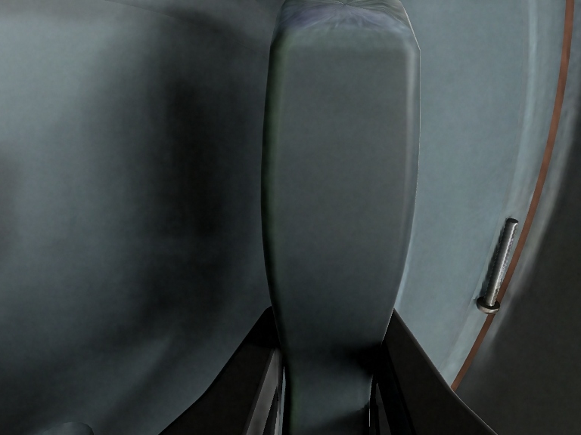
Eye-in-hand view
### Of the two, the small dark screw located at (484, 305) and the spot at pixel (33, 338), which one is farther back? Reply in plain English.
From the camera's viewpoint, the farther of the small dark screw located at (484, 305) and the spot at pixel (33, 338) is the small dark screw located at (484, 305).

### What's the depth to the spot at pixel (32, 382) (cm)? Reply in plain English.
Looking through the camera, the spot at pixel (32, 382) is about 10.3 cm away.

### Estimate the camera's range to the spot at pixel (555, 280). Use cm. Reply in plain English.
The z-distance from the camera to the spot at pixel (555, 280) is 19.1 cm.

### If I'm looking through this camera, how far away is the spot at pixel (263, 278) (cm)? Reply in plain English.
The spot at pixel (263, 278) sits 12.7 cm from the camera.

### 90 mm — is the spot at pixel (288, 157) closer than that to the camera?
Yes.

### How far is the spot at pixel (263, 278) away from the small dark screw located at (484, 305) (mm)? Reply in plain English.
The small dark screw located at (484, 305) lies at a distance from the spot at pixel (263, 278) of about 101 mm.

